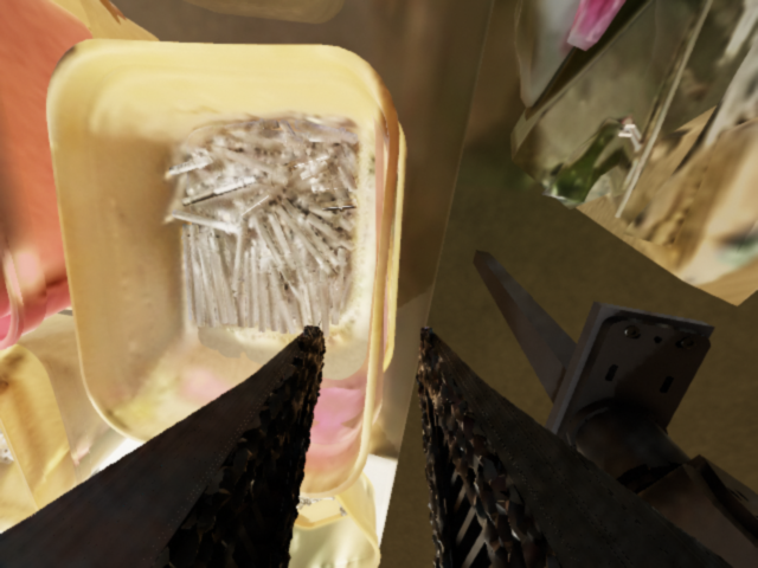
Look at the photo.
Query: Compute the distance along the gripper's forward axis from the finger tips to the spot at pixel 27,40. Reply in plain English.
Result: About 10.3 centimetres, forward only.
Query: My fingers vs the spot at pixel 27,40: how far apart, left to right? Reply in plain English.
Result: 16.2 centimetres to the left to line up with the spot at pixel 27,40.
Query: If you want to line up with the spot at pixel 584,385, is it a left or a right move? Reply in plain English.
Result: Right, that's it.
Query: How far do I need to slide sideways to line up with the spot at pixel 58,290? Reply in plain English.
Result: Looks like 16.6 centimetres to the left.
